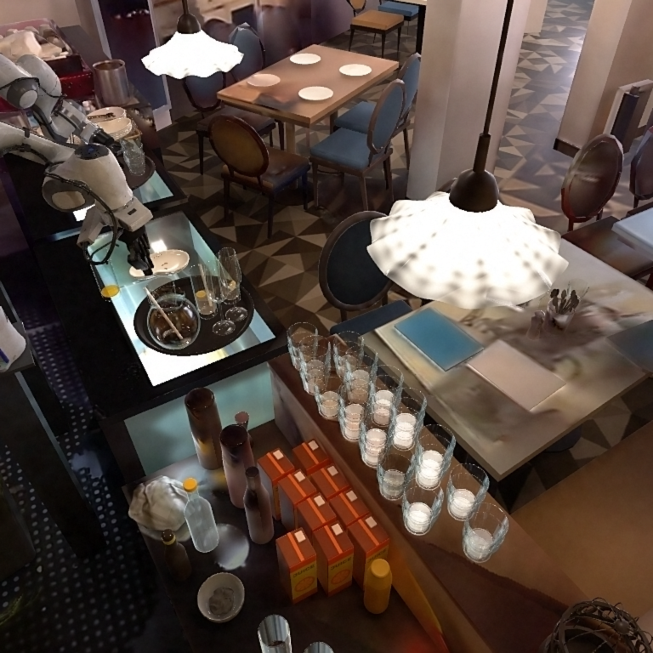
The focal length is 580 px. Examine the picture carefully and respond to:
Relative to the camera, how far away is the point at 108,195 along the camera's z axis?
51.18 inches

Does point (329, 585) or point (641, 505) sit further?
point (641, 505)

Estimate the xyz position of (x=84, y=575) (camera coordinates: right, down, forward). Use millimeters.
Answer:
(-936, 962, 2260)

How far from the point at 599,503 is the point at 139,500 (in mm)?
1607

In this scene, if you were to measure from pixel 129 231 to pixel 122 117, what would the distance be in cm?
152.4

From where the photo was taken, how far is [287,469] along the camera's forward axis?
1.468 m

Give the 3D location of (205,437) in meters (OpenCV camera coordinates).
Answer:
(-0.329, 0.302, 1.588)

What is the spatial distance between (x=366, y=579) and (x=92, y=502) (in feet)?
5.262

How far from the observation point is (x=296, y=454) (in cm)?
150.2

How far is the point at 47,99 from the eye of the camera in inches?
80.61

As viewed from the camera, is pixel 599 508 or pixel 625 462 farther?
pixel 625 462

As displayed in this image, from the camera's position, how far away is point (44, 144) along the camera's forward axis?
1323mm

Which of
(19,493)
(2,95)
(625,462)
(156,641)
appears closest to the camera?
(2,95)

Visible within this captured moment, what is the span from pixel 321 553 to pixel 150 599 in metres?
1.197

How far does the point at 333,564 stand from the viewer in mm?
1327

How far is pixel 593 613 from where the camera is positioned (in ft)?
3.385

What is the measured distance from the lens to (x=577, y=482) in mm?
2195
